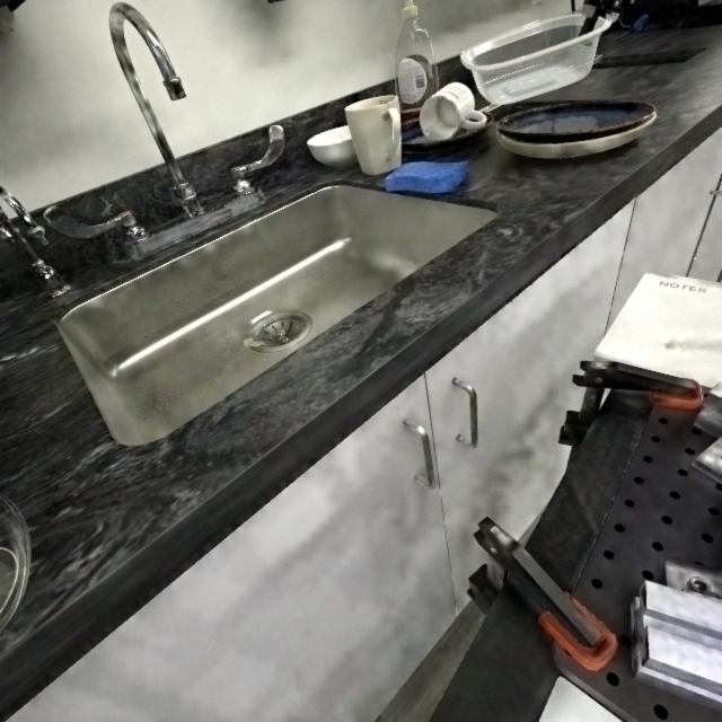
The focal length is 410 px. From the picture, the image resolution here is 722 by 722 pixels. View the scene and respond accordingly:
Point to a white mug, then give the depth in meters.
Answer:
[443, 124], 0.856 meters

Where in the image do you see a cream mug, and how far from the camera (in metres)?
[381,140], 0.710 metres

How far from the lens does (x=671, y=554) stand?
302mm

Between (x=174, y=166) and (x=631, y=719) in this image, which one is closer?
(x=631, y=719)

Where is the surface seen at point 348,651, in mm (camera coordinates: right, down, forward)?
(-18, 395, 561)

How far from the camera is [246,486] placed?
0.999 ft

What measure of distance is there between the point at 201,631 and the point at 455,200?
0.601 metres

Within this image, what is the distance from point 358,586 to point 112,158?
75.0 centimetres

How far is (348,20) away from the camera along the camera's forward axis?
2.771 feet

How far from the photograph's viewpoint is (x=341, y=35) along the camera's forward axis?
2.780 feet

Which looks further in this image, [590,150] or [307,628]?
[590,150]

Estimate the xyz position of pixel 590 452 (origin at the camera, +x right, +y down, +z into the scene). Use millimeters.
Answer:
(218, 87, 392)

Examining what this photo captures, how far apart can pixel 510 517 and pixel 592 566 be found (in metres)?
0.571

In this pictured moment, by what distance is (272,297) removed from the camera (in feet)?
2.554

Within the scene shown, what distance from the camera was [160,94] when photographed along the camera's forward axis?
68.6 centimetres

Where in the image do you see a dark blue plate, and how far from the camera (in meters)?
(617, 114), 0.658 meters

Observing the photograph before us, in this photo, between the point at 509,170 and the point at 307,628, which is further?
the point at 509,170

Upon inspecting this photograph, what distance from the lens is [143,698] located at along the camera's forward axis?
331mm

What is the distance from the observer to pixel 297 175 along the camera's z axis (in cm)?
86.2

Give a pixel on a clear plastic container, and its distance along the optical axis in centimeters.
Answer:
(511, 73), 52.1 centimeters

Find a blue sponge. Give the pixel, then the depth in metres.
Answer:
(412, 179), 0.645 metres

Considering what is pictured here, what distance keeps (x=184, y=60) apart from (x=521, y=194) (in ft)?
1.960
